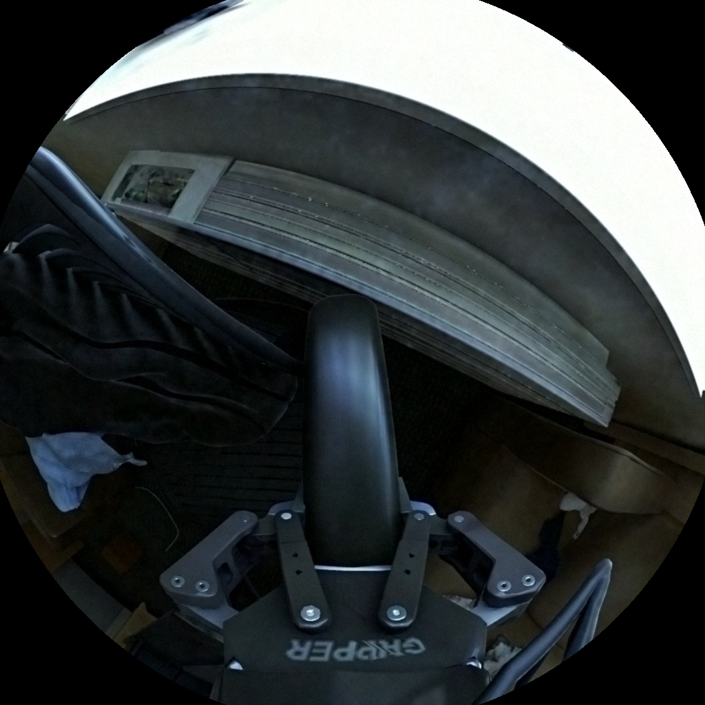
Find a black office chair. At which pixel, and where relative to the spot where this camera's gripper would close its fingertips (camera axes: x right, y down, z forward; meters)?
(352, 507), offset (0.000, -0.013, -0.041)

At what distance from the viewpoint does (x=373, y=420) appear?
0.132m

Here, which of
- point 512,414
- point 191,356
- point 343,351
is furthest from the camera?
point 512,414

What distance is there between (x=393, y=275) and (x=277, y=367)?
0.188m

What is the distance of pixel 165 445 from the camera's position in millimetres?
439

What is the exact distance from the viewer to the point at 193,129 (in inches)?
8.37

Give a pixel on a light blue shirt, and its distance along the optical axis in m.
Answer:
(86, 451), 0.218 m

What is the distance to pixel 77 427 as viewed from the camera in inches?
8.35

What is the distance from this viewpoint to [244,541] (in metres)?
0.095

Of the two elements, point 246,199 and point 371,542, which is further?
point 246,199

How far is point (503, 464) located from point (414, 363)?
46.0 cm

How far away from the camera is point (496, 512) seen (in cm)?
48.1

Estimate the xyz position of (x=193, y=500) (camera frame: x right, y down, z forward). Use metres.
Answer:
(-0.357, 0.332, 0.437)

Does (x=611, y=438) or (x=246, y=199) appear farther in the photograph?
(x=611, y=438)

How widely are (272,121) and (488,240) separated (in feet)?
0.947

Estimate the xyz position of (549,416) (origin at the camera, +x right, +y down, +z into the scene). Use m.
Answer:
(0.891, 0.288, 0.904)

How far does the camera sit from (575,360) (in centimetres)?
29.3

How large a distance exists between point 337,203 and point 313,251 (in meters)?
0.078

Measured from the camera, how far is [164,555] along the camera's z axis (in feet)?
3.093
